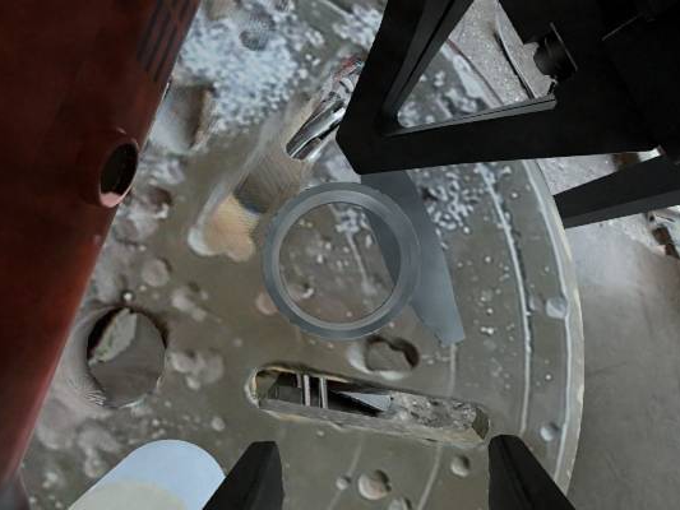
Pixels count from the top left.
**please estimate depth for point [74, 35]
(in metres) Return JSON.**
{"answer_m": 0.110}

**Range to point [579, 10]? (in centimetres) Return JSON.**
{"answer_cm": 8.4}

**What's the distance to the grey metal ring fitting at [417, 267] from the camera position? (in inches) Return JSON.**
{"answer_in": 5.0}

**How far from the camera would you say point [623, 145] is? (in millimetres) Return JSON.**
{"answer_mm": 89}

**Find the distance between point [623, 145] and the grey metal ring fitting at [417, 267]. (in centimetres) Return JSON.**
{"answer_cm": 5.4}

